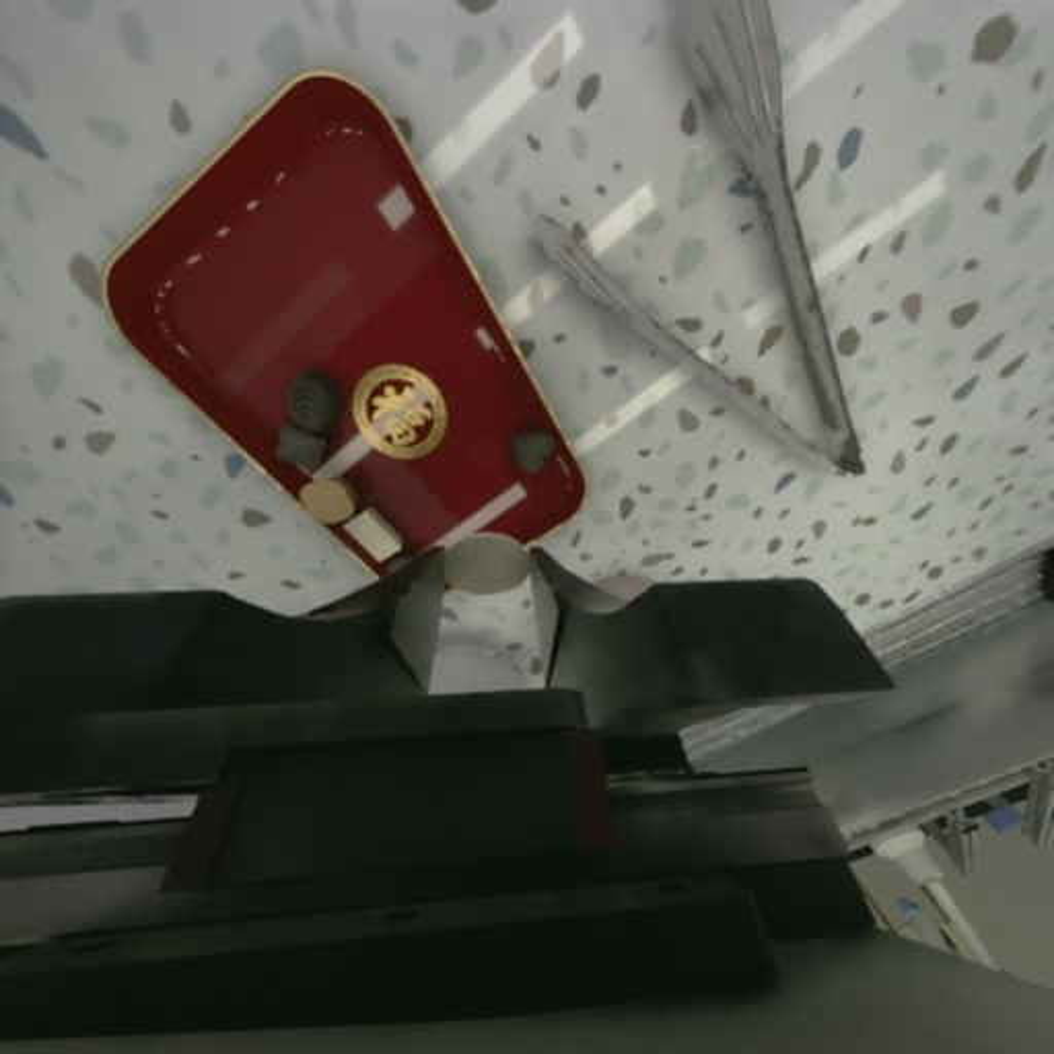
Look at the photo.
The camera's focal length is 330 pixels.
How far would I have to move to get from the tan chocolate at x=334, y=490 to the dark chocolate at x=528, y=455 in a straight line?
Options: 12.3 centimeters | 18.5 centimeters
12.3 centimeters

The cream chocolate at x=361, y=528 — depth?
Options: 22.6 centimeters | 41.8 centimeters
22.6 centimeters

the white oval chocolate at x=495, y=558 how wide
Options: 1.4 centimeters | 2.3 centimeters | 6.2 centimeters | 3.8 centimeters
3.8 centimeters

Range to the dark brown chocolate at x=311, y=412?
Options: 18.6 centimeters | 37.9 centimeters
18.6 centimeters

